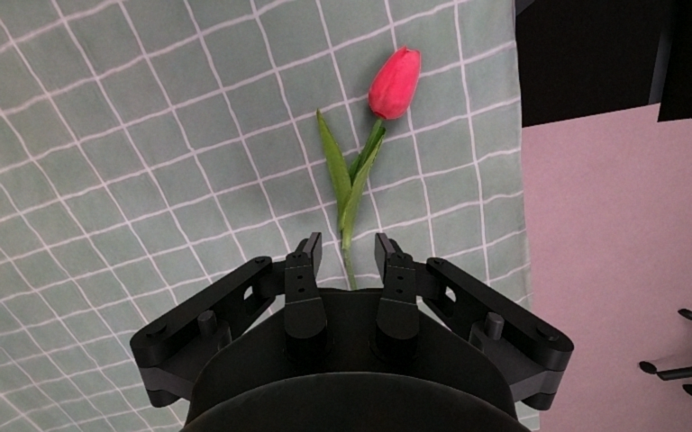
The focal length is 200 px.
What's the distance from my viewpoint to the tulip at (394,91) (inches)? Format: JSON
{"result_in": 5.4}
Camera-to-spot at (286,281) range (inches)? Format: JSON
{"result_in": 3.2}
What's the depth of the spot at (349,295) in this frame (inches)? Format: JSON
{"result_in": 3.2}
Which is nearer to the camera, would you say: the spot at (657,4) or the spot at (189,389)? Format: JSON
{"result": "spot at (189,389)"}
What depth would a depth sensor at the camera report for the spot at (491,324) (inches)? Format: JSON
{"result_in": 2.7}
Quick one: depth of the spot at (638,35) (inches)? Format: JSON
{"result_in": 6.5}
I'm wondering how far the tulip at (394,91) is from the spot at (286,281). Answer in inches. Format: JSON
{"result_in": 5.4}
